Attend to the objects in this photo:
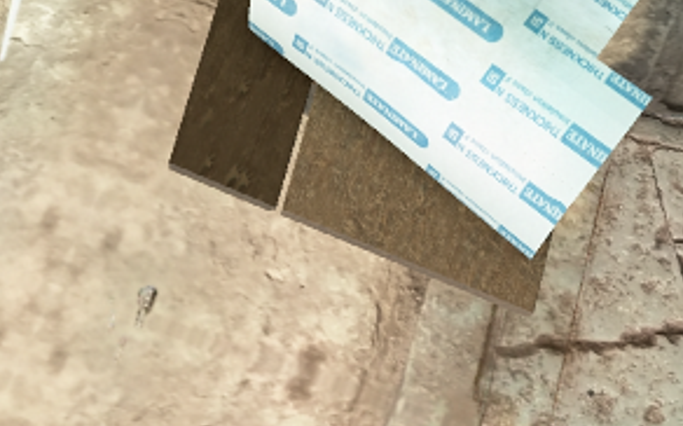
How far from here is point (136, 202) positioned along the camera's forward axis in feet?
4.96

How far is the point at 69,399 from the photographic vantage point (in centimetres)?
146.2

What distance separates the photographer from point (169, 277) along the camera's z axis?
149.8 cm

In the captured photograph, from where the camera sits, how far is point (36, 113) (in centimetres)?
152.6

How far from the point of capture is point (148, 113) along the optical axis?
1.54m

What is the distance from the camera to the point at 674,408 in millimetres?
1510

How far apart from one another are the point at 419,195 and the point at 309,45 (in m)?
0.14

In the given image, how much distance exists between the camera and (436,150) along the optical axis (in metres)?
0.97

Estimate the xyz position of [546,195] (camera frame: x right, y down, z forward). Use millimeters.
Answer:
(139, -12, 937)

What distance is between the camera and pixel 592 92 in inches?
36.43

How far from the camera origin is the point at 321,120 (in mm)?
1018

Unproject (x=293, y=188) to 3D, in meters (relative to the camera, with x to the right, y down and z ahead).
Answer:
(-0.035, -0.018, 1.005)

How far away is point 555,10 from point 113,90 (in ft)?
2.37

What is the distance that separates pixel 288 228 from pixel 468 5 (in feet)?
2.05

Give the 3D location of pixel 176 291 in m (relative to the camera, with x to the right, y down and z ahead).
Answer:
(-0.181, 0.086, 1.495)
